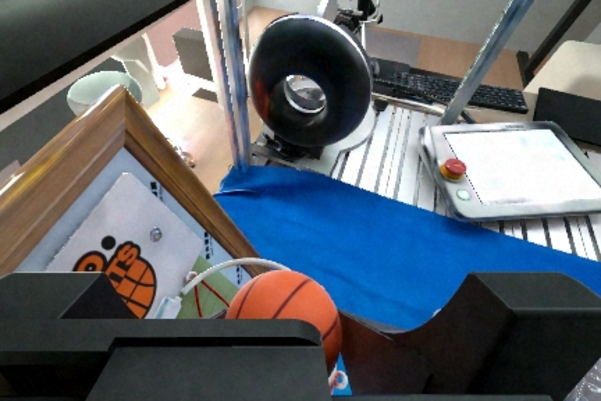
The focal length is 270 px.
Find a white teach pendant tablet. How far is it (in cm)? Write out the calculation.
Location: (468, 188)
Endpoints: (430, 174), (596, 167)
Span in the image = sqrt((596 - 430)**2 + (174 - 167)**2) = 166 px
Physical span ~ 33.2 cm
Depth = focal length * physical span / span in the image = 270 * 33.2 / 166 = 54.0 cm
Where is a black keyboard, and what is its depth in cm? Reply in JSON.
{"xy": [489, 96], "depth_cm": 73.6}
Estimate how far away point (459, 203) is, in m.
0.490
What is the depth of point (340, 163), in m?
0.601
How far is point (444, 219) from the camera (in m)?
0.519
